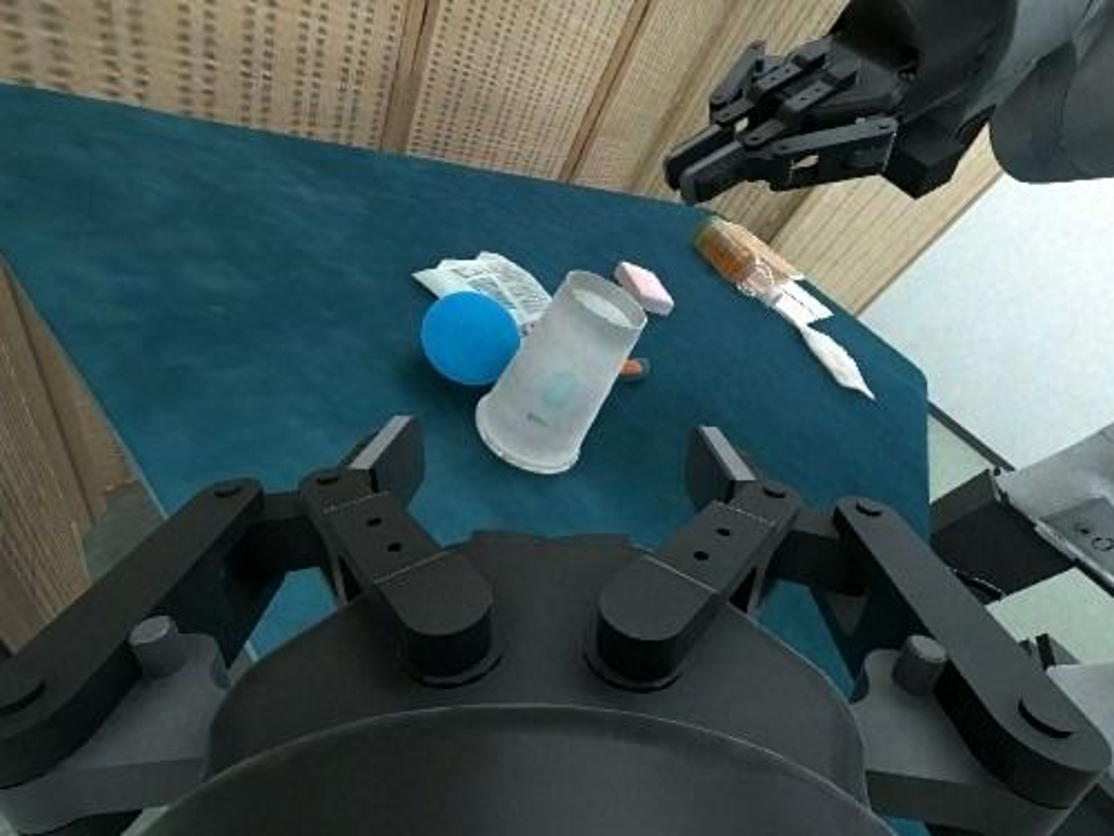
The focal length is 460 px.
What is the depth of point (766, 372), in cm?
62.0
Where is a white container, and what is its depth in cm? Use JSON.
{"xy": [568, 356], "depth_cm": 24.7}
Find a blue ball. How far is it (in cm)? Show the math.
Position in the image: (483, 330)
Edge pixels: (444, 375), (493, 298)
Apparent span = sqrt((493 - 444)^2 + (375 - 298)^2) = 91 px
Actual span ≈ 5.7 cm
Distance = focal length * actual span / apparent span = 460 * 5.7 / 91 = 28.8 cm
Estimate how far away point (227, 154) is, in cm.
37.1
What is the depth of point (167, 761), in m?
0.057
